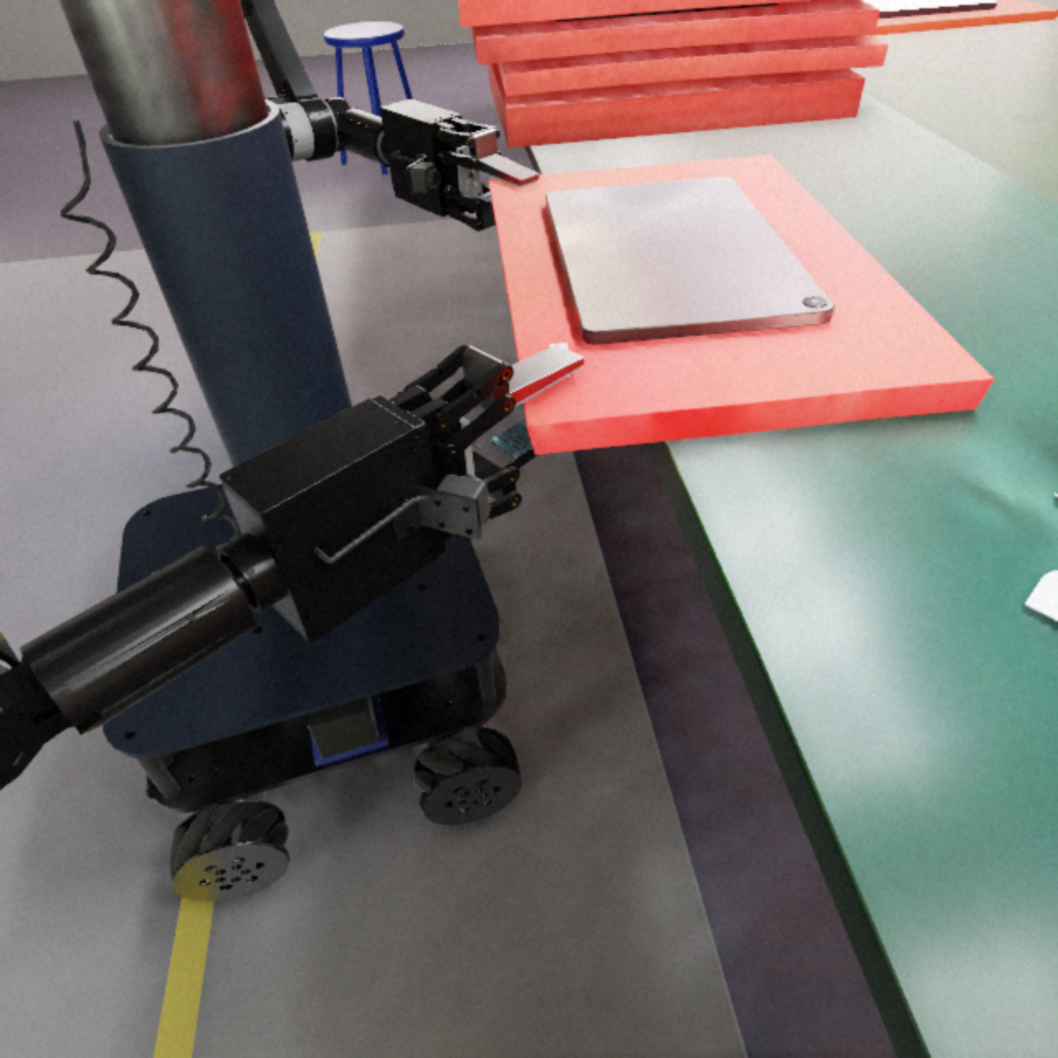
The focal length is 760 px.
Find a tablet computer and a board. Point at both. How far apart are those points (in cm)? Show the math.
Tablet computer: pixel (691, 271), depth ≈ 54.0 cm
Board: pixel (814, 15), depth ≈ 80.8 cm
Gap in the image plane ≈ 40.9 cm
Depth gap = 80.8 - 54.0 = 26.8 cm
Distance = √(gap in the image plane² + depth gap²) = √(40.9² + 26.8²) = 48.9 cm
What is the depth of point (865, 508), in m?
0.403
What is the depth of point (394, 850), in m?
1.042
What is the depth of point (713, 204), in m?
0.628
